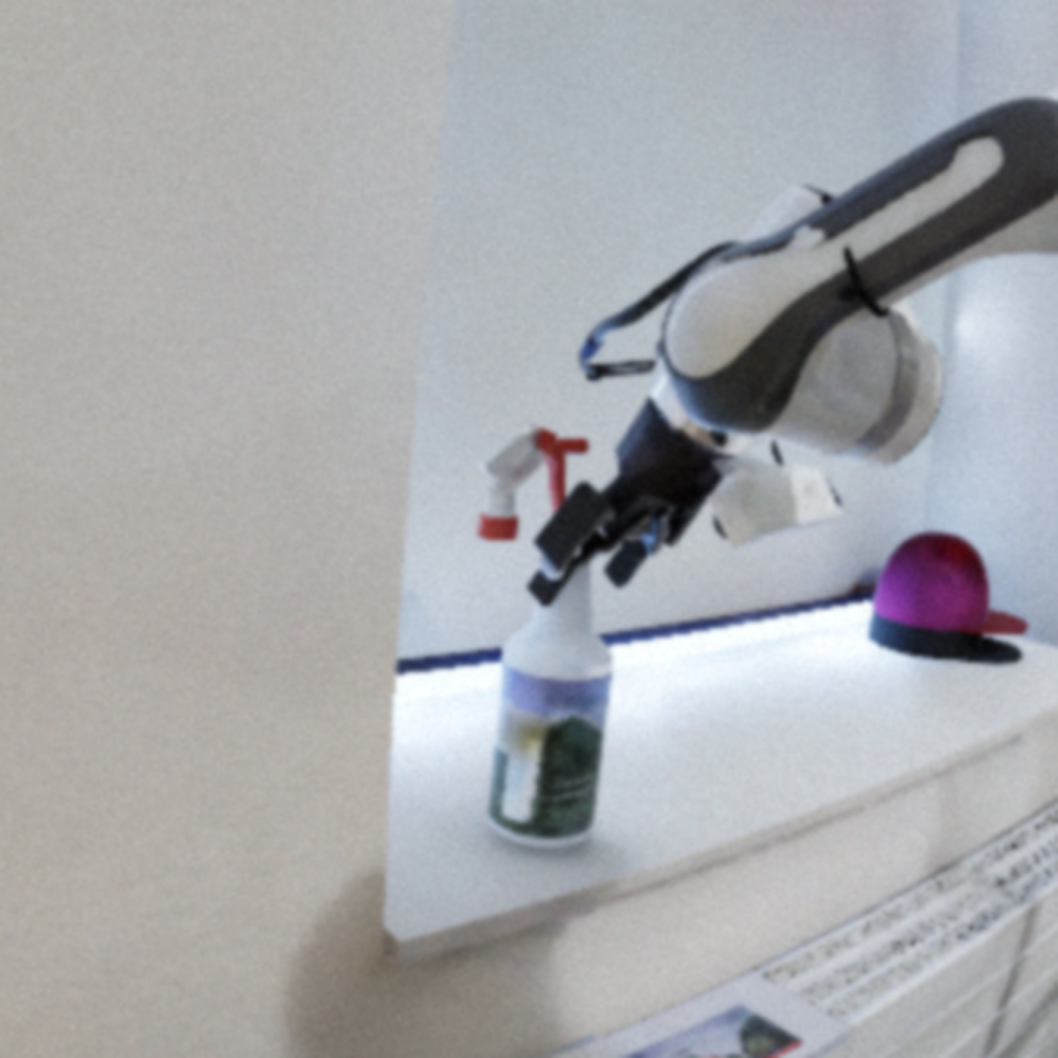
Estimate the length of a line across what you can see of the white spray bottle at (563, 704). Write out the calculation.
Real span: about 8.3 cm
Opposite edges: (499, 698), (608, 709)
Apparent span = sqrt((608 - 499)^2 + (709 - 698)^2) = 110 px
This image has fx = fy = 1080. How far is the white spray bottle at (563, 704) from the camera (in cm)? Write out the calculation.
Distance = focal length * real span / apparent span = 1080 * 8.3 / 110 = 81.5 cm
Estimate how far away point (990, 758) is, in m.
1.148
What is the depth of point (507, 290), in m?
1.106
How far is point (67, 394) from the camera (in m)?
0.496
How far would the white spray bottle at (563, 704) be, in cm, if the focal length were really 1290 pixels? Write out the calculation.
Distance = focal length * real span / apparent span = 1290 * 8.3 / 110 = 97.3 cm
